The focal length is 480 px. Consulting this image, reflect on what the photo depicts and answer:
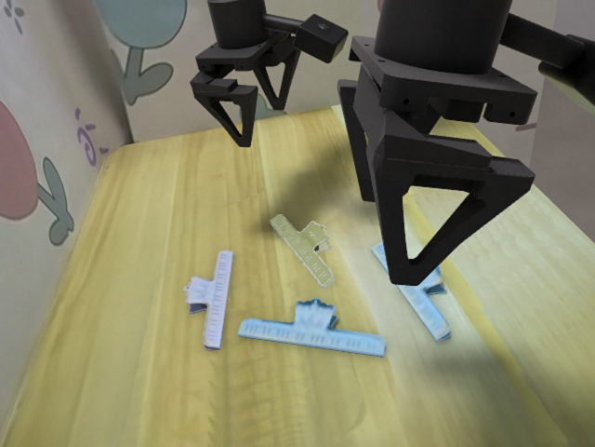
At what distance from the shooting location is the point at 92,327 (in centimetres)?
52.5

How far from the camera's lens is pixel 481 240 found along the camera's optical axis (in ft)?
1.803

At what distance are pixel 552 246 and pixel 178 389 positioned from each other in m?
0.417

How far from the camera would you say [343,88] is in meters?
0.289

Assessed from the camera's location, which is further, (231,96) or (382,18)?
(231,96)

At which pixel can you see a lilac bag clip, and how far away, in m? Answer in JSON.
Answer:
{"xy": [207, 291], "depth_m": 0.529}

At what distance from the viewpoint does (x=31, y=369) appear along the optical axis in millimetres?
490

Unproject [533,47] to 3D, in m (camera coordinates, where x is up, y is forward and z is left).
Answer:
(0.083, 0.229, -0.112)

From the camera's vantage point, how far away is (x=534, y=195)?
603 millimetres

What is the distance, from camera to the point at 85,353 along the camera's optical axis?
0.497 meters

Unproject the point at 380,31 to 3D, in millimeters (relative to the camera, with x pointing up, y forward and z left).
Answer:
(89, 225, -39)

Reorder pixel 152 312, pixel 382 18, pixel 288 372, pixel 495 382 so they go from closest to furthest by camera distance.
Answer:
pixel 382 18 → pixel 495 382 → pixel 288 372 → pixel 152 312

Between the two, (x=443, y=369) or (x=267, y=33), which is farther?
(x=267, y=33)

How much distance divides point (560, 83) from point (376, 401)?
28.3 cm

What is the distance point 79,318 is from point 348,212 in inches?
13.50

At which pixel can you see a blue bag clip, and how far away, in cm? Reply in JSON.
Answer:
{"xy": [438, 326], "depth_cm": 45.3}

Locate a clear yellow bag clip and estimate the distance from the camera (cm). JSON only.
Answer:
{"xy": [306, 253], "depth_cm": 56.2}

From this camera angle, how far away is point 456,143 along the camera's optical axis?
198mm

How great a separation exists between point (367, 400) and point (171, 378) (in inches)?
7.27

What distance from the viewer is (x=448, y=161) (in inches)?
7.46
